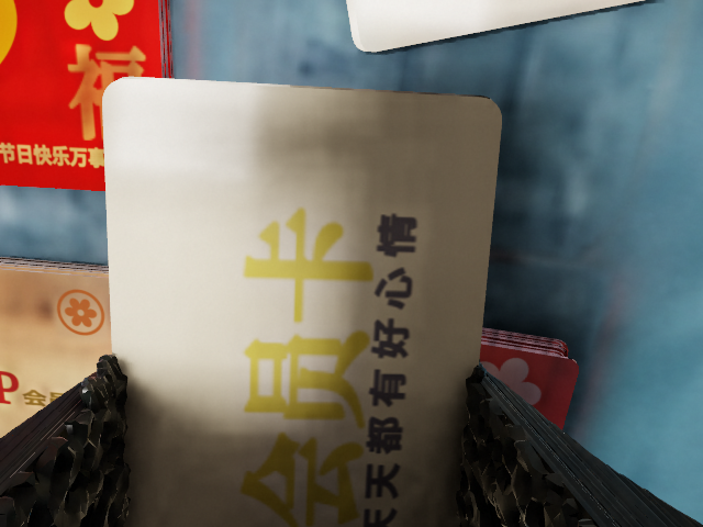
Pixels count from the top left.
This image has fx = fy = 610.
What's the z-distance of point 192,15 from the camera?
=> approx. 0.144 m
For the log: distance between point 491,425 and point 346,281?
=> approx. 0.028 m
Could you estimate how far point 346,281 is from the camera?
=> approx. 0.089 m
Note to self: check how much farther point 594,86 is from the camera than point 491,425.
=> approx. 0.057 m
Can you tell how far point 370,354 is from the camera?
=> approx. 0.091 m
